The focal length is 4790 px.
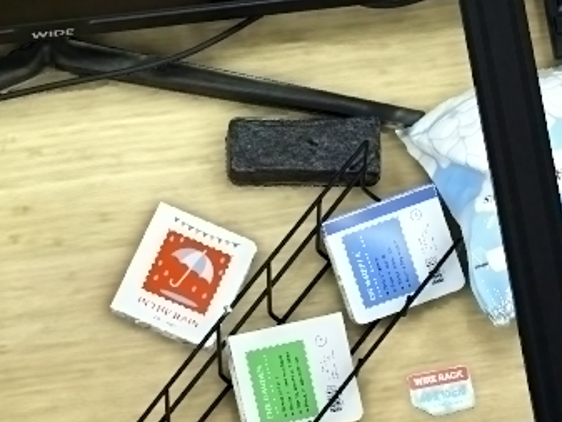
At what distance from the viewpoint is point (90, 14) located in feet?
12.691

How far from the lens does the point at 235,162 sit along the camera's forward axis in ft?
12.797

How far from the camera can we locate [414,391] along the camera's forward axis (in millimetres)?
3870

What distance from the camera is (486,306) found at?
3830 mm

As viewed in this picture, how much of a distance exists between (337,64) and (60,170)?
0.248 meters

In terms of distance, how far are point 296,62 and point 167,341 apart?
0.266 m

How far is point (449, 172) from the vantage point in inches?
153.74

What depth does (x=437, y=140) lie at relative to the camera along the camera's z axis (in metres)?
3.886

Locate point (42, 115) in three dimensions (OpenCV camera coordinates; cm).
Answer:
(-19.6, -7.8, 393.9)

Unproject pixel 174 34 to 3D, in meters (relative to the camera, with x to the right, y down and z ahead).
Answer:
(-0.088, -0.146, 3.969)

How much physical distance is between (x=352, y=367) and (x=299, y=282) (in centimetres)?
9.2

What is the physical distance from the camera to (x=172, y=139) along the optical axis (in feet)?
12.917

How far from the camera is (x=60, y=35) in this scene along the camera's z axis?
388.5cm

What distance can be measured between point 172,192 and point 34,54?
163mm
